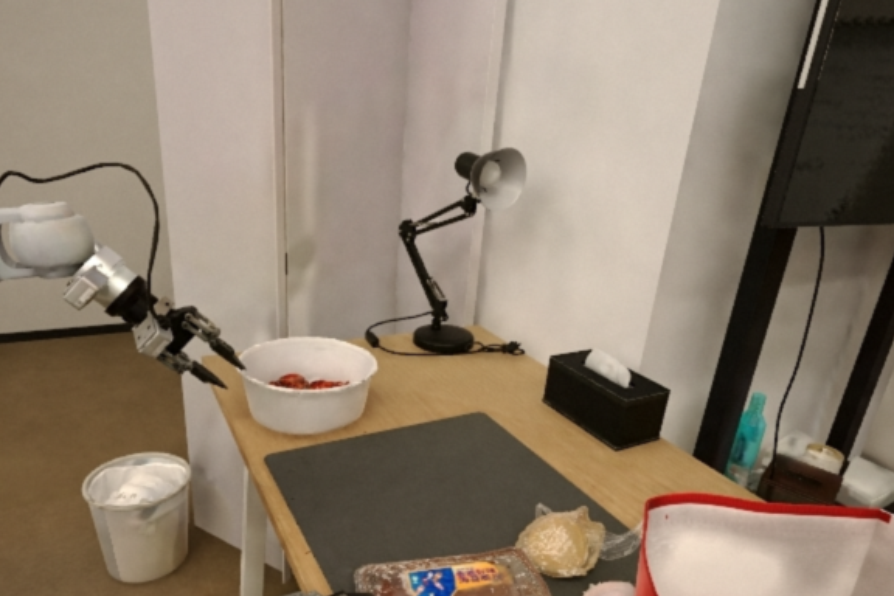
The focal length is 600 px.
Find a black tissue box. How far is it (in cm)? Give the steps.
Location: (582, 388)
Edges: (547, 366), (661, 431)
Size in the image = √((661 − 547)² + (431 − 366)²) = 131 px
Actual size ≈ 23.1 cm
Depth = focal length × actual size / size in the image = 600 × 23.1 / 131 = 105.8 cm
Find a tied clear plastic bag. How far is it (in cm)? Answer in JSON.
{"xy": [567, 553], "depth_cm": 72.2}
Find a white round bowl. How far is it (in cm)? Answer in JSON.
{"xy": [323, 363], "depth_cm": 115.0}
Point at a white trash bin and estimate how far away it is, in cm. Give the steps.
Location: (126, 516)
Edges: (136, 453), (136, 582)
Size in the image = 582 − 453 = 129 px
Actual size ≈ 34.7 cm
Depth = focal length × actual size / size in the image = 600 × 34.7 / 129 = 161.4 cm
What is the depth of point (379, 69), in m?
1.524
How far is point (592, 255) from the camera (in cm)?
119.4
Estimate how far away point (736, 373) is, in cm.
108.6
